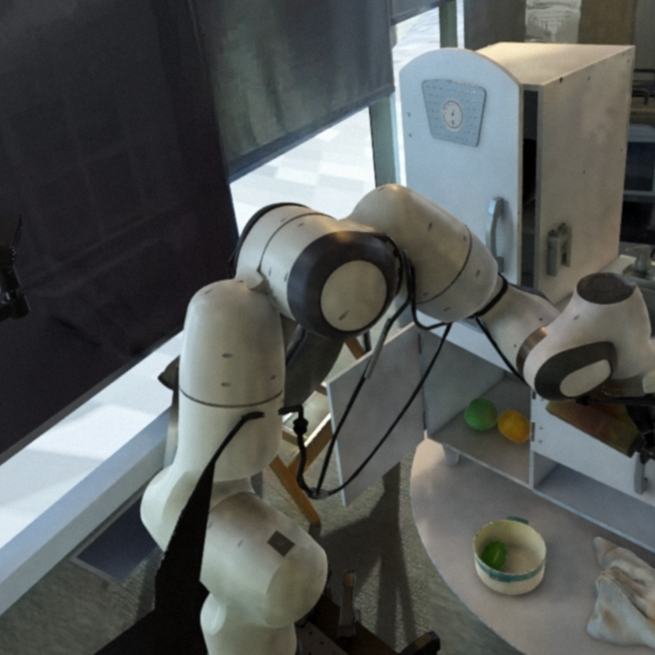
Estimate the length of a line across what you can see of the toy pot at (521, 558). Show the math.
True size ~ 13.4 cm
Edges: (505, 519), (516, 594)
Size in pixels = sqrt((516 - 505)**2 + (594 - 519)**2) = 76 px
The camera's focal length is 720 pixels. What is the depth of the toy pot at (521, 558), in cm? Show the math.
Distance = focal length * true size / size in pixels = 720 * 13.4 / 76 = 126.9 cm
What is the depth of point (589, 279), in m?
0.918
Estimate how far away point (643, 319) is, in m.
0.902
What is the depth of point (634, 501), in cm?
130.6
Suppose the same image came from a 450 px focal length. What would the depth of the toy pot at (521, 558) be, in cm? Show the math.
Distance = focal length * true size / size in pixels = 450 * 13.4 / 76 = 79.3 cm
